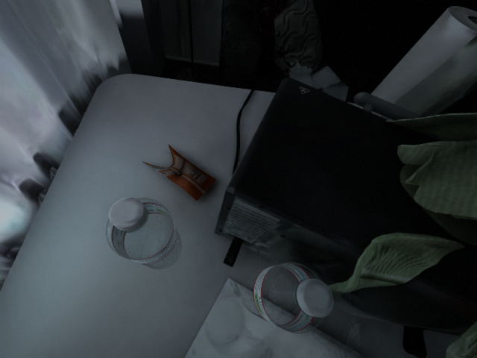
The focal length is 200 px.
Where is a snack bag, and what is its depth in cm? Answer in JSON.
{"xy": [182, 169], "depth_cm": 38.9}
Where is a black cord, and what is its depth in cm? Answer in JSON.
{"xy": [251, 92], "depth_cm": 55.5}
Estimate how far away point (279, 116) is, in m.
0.238
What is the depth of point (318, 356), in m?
0.268
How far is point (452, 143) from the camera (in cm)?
17.2
